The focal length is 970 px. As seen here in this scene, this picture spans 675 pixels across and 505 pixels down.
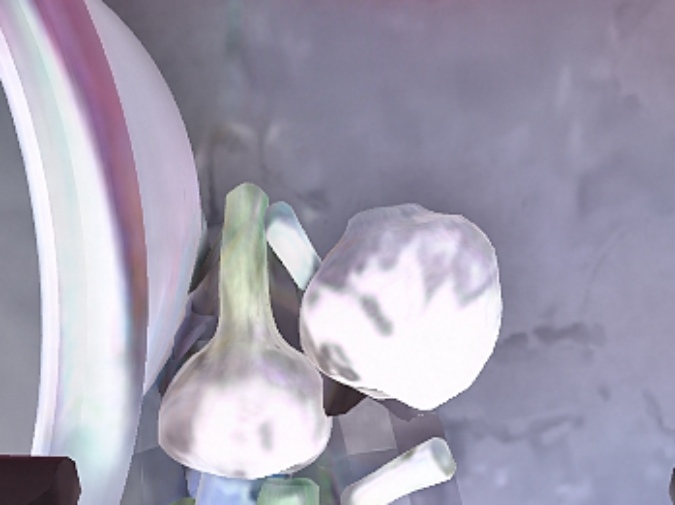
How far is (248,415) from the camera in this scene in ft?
0.752

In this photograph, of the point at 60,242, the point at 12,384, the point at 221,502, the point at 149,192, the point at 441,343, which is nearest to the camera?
the point at 60,242

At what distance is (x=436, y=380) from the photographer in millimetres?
222

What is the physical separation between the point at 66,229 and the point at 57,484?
6.0cm

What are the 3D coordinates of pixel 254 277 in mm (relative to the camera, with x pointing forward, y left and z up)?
(248, 21, -6)

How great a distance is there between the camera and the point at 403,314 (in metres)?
0.221

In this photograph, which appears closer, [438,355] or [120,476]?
[120,476]

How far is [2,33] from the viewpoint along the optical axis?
126 millimetres

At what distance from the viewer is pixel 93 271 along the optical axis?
13.6cm

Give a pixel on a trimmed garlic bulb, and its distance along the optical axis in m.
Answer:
(420,271), 0.221 m

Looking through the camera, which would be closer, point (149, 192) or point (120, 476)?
point (120, 476)

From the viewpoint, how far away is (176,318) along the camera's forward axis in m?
0.250

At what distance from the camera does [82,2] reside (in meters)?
0.141

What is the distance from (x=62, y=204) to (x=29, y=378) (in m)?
0.156

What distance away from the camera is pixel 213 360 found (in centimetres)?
23.9

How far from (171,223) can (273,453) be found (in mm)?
59

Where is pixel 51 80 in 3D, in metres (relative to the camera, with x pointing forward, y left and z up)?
(0.134, 0.039, 0.024)
